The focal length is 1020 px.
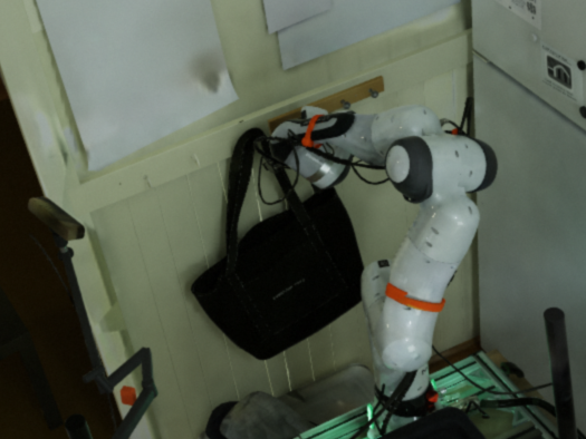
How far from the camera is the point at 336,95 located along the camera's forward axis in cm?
258.5

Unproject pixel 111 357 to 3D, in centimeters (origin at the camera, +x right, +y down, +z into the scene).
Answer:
(-49.3, 37.3, 277.8)

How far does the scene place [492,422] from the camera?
2353 mm

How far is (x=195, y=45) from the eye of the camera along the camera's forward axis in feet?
7.501

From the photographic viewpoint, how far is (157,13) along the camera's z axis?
2.207 metres

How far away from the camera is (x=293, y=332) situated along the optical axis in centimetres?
283.8

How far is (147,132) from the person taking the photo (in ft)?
7.604

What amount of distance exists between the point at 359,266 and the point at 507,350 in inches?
25.58

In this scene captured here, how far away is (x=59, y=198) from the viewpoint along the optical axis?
239.4 centimetres

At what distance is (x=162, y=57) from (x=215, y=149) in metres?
0.341

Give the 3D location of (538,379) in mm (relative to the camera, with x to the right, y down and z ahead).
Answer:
(683, 444, 3131)

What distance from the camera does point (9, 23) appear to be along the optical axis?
6.785 ft
